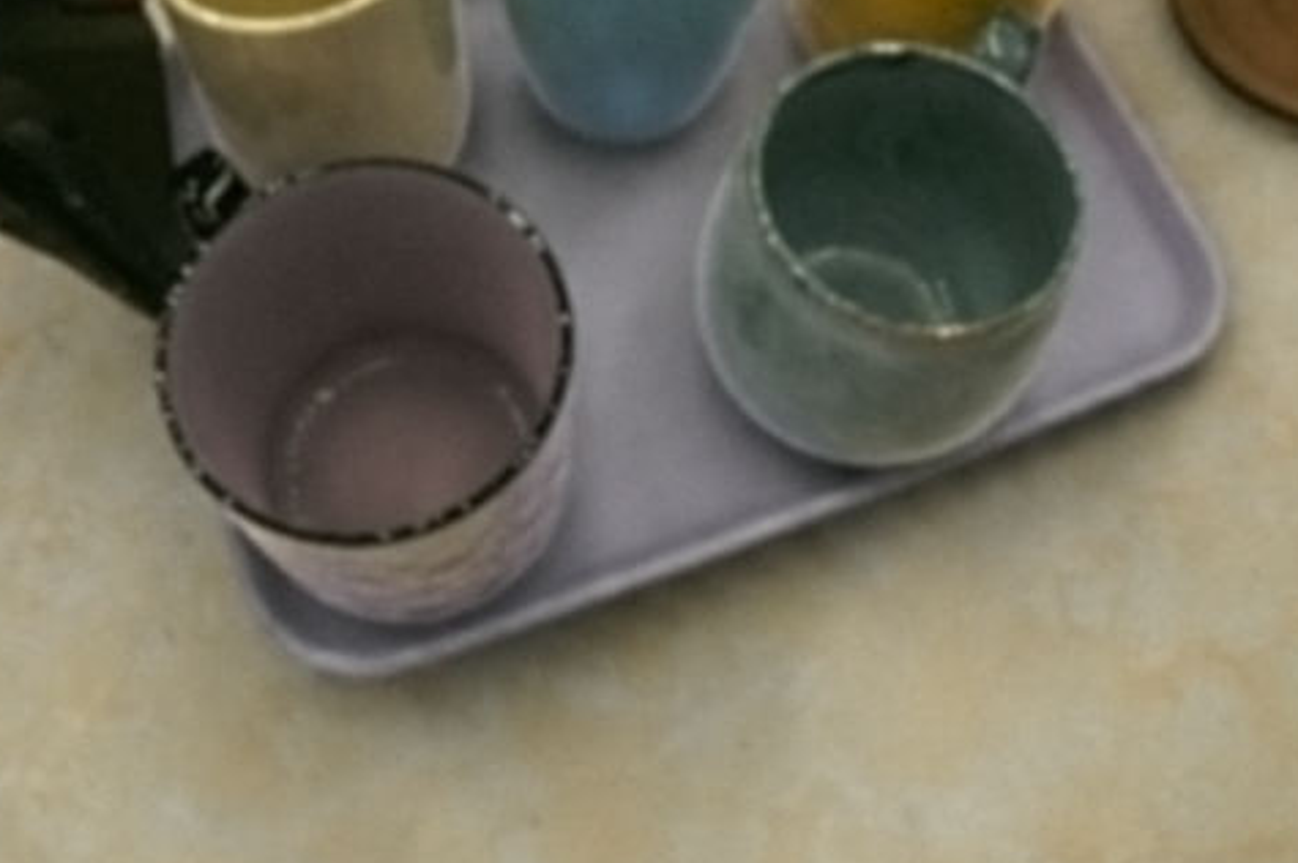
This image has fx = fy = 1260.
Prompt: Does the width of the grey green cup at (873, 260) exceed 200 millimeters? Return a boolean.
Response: False

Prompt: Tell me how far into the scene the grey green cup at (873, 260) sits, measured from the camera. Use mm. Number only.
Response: 372

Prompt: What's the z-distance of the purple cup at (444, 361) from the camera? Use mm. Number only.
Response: 336

